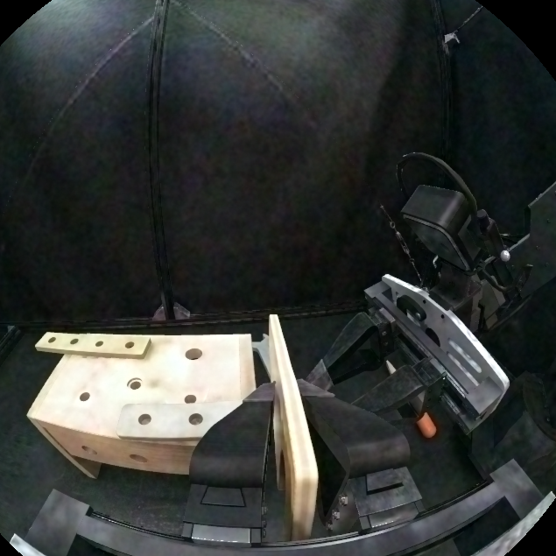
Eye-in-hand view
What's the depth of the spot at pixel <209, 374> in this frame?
about 0.192 m

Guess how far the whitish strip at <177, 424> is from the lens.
about 0.136 m

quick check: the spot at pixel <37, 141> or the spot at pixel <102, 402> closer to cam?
the spot at pixel <102, 402>

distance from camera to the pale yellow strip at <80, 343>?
about 0.192 m

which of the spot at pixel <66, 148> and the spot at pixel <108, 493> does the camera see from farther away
the spot at pixel <66, 148>

